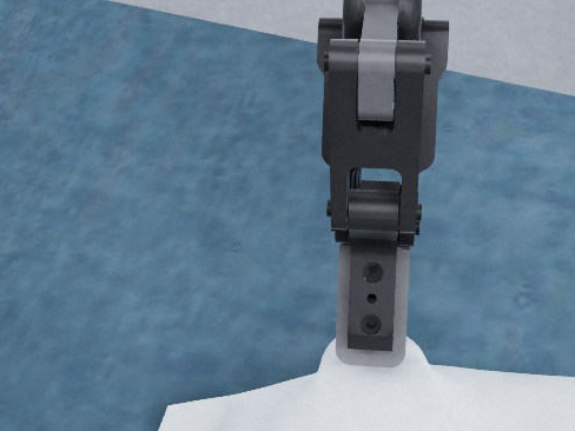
**What's the distance from my viewpoint to point x=339, y=7?**
1.431 m

**Tell me how far into the scene point x=239, y=12 sits, measured from the camera.**
1.444 m

**how much behind point x=391, y=53 is point x=204, y=411**
0.108 m

**Estimate the distance that separates point x=166, y=418 and point x=339, y=7.**
1.186 m

**Is point x=166, y=418 nearer than 0.2 m to the camera or not?**
no

**Estimate the true distance between point x=516, y=430 and point x=239, y=12.**
1.243 m

**camera to point x=516, y=430 distance pls**
0.280 m

**Let me know the depth of point x=482, y=51.**
1.359 m

